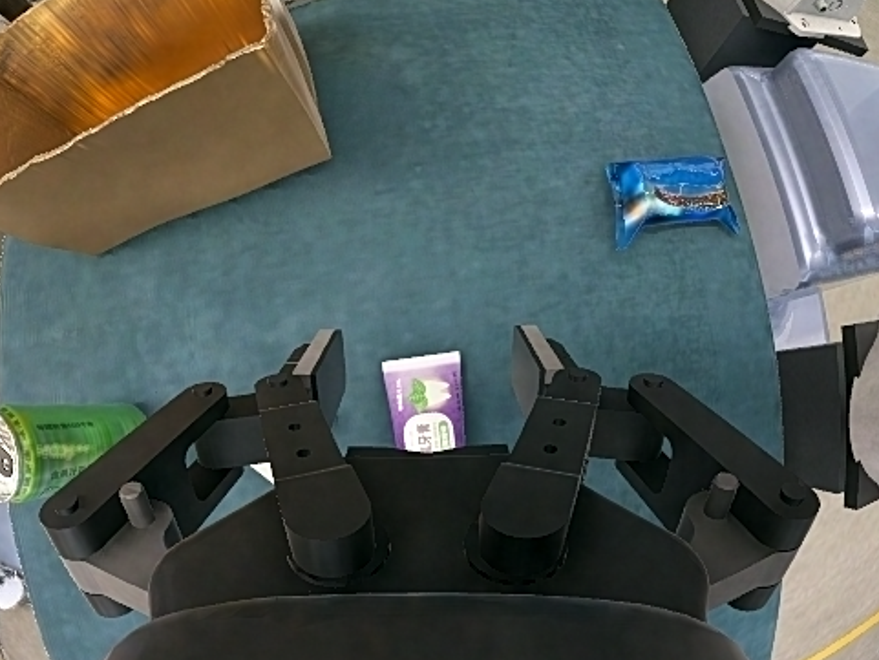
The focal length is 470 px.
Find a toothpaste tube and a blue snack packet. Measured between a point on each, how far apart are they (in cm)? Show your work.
Toothpaste tube: at (423, 414), depth ≈ 29.4 cm
Blue snack packet: at (638, 189), depth ≈ 29.7 cm
Gap across the image ≈ 21.2 cm
Depth gap = 29.7 - 29.4 = 0.3 cm
Total distance = sqrt(gap across the image^2 + depth gap^2) = sqrt(21.2^2 + 0.3^2) = 21.2 cm
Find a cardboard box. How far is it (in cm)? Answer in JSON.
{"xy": [218, 68], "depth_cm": 19.8}
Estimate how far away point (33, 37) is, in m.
0.228
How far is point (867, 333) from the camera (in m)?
0.283
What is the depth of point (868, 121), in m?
0.307
